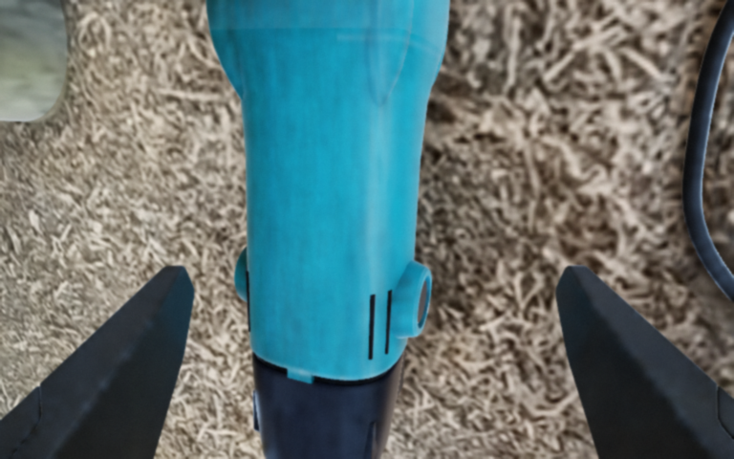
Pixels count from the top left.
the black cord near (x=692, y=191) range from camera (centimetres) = 15.1
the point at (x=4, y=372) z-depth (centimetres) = 32.1
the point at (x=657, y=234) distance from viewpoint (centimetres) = 16.3
